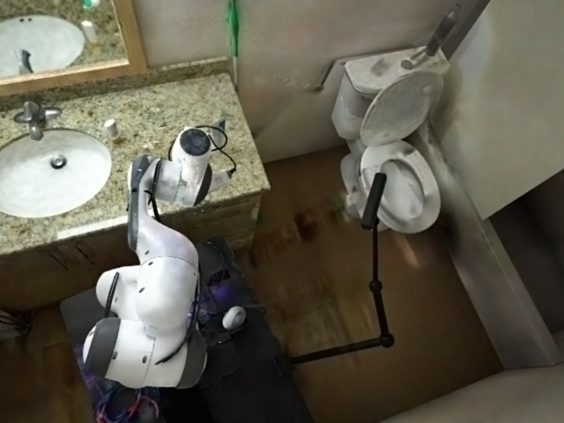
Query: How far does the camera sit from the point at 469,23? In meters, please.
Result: Approximately 1.99 m.
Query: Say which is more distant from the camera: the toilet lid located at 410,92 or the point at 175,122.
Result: The toilet lid located at 410,92.
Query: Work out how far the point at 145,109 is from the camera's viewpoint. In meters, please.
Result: Approximately 1.61 m.
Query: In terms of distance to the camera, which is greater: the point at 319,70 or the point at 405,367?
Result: The point at 405,367.
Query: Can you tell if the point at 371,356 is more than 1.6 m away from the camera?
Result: Yes.
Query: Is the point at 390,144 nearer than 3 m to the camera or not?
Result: Yes.
